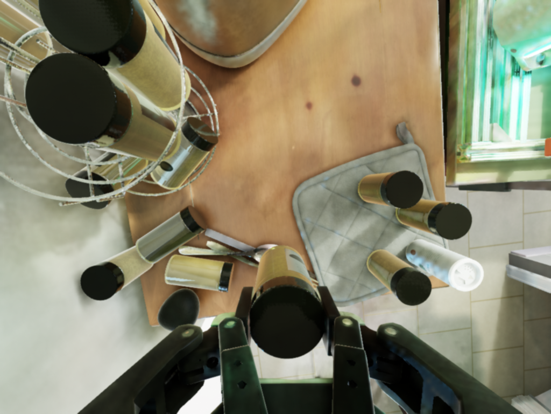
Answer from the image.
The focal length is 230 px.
the wire rack at [190, 108] vs pixel [538, 248] nearer: the wire rack at [190, 108]
pixel [440, 359] camera distance: 9 centimeters
spatial distance the white cylindrical container at [458, 268] to pixel [440, 359]: 25 centimeters
the white cylindrical container at [458, 268] distance from viewpoint: 28 centimeters
